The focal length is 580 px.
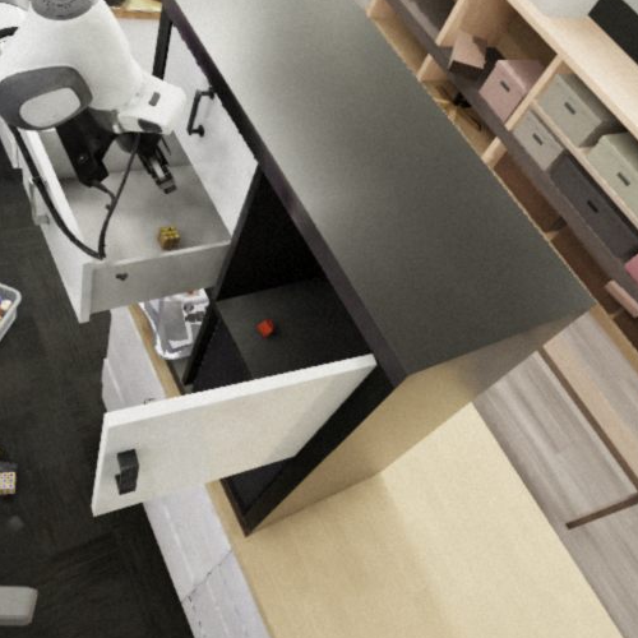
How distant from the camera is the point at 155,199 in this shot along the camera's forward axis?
116.5 centimetres

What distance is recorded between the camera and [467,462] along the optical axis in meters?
1.59

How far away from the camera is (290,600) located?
122.4 centimetres

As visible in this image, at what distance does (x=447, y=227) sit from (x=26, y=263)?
213.2 centimetres

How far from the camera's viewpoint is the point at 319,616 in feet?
4.03

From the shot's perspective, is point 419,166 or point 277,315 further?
point 277,315

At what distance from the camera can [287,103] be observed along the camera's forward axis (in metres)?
0.90

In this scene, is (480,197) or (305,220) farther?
(480,197)

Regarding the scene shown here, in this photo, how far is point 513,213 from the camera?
0.95 meters

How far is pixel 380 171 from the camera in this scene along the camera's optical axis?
0.89 meters

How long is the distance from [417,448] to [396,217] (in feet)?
2.91

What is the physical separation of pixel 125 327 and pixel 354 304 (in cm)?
101.7

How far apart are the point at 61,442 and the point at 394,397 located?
5.662 feet

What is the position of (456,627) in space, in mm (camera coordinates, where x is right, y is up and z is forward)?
(317, -711, 1322)

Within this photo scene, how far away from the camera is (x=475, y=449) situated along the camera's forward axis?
162.6cm

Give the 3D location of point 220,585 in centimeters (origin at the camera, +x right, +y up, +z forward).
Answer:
(-24.5, -66.1, 141.0)

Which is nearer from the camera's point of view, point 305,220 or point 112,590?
point 305,220
